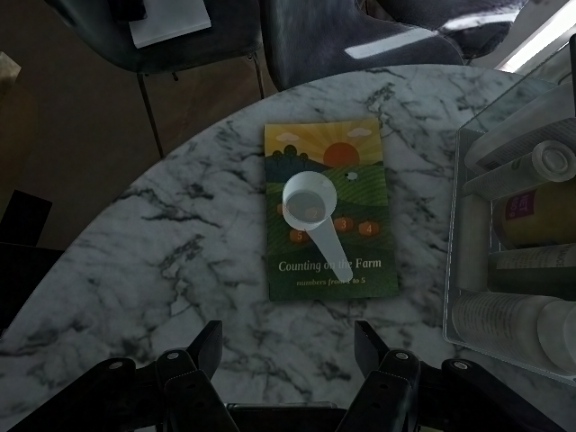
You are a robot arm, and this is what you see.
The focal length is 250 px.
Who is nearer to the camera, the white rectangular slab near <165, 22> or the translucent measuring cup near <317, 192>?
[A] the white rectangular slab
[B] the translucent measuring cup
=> [B]
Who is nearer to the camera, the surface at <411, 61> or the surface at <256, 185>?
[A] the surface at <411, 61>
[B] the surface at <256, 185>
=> [B]
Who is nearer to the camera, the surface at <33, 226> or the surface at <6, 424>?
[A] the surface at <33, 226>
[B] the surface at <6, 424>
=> [B]
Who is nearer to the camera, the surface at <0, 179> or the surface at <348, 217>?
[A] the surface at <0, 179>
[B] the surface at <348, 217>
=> [B]
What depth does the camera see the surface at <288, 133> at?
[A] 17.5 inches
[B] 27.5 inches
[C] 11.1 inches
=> [C]
